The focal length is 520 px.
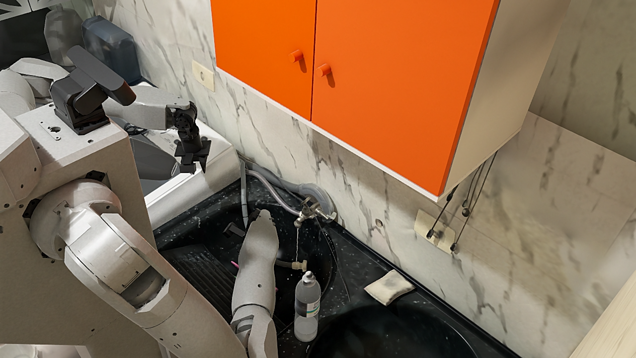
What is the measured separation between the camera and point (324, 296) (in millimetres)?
1517

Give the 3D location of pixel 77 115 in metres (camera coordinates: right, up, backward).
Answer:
(-0.427, 0.113, -0.924)

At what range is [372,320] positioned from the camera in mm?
1551

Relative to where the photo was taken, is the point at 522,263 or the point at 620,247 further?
the point at 522,263

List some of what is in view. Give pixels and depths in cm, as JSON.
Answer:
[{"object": "grey drain hose", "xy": [319, 190], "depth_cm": 163.3}, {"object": "clear bottle", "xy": [306, 300], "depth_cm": 127.2}, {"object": "thin purplish-grey hose", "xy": [265, 183], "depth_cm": 176.8}]

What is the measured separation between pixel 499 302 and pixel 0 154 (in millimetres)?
1150

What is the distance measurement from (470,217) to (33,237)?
940 millimetres

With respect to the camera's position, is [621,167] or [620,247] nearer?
[621,167]

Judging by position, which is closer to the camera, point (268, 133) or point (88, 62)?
point (88, 62)

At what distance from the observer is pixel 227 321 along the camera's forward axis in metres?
1.48

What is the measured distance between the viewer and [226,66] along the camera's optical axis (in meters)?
1.17

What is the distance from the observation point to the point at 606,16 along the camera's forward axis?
0.85 meters

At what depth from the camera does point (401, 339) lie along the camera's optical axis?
156.2 centimetres

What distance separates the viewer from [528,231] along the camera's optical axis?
1.16 m

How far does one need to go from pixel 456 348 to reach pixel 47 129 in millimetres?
1172

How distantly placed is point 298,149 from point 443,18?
988 mm

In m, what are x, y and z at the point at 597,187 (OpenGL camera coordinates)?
(0.537, -0.017, -0.999)

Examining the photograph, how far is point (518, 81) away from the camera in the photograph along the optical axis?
888 mm
